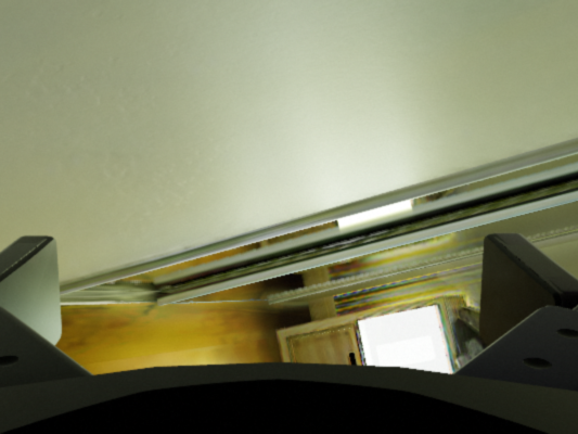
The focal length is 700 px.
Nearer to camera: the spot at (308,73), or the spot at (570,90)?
spot at (308,73)
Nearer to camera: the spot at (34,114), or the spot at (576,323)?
spot at (576,323)
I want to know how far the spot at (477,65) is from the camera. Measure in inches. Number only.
26.3
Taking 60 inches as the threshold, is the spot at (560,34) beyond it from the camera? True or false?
False
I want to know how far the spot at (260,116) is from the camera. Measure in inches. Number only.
27.0
